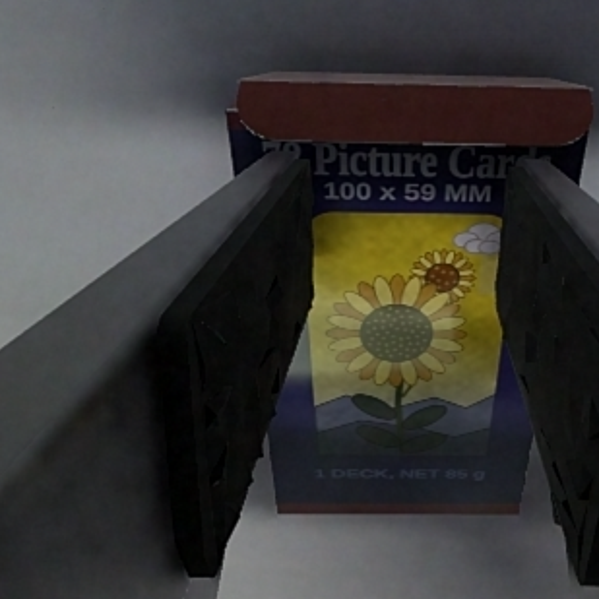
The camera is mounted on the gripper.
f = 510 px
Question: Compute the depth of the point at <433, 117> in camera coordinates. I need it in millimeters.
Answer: about 70 millimetres

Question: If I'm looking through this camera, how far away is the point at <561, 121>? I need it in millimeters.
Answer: about 66 millimetres

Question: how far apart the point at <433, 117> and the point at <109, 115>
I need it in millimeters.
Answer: about 80 millimetres

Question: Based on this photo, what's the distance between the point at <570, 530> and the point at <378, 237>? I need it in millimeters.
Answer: about 55 millimetres

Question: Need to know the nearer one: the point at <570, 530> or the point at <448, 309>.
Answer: the point at <570, 530>

